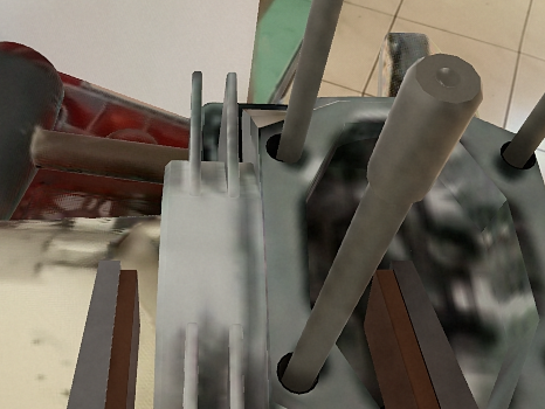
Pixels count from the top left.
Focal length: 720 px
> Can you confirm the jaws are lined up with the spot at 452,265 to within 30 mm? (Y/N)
N
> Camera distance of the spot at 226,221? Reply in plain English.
The depth is 156 mm.
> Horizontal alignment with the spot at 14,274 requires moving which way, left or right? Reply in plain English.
The spot at 14,274? left.
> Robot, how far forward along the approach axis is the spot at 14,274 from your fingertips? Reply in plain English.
79 mm along the approach axis.
